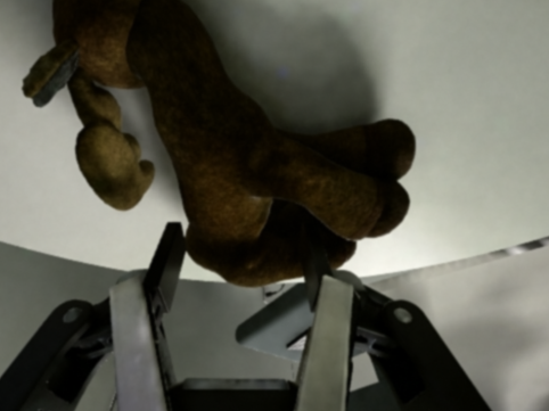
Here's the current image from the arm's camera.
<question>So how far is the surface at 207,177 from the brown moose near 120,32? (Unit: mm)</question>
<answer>61mm</answer>
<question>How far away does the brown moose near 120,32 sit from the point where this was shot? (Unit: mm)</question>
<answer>79mm</answer>
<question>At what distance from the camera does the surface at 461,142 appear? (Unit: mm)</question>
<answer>168mm</answer>
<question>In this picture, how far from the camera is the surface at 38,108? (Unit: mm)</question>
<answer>123mm</answer>
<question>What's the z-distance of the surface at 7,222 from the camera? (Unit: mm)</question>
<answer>169mm</answer>
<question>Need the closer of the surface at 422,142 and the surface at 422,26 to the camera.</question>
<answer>the surface at 422,26</answer>
